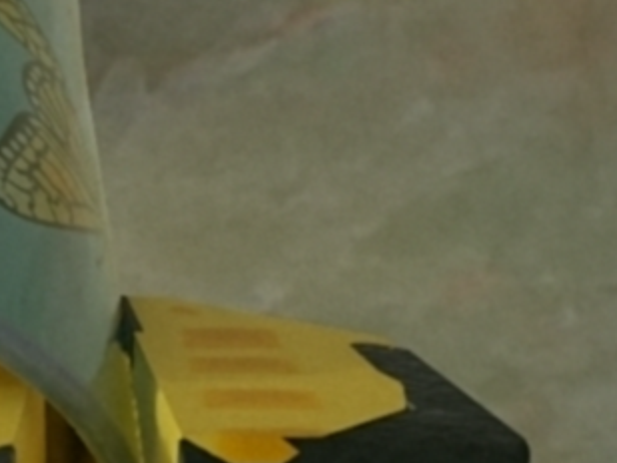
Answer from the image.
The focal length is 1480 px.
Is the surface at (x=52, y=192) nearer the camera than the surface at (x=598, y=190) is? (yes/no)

Yes.

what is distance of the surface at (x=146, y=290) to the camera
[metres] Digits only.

0.319

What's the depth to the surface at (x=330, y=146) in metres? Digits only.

0.298

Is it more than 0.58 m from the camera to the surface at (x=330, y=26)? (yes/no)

No.

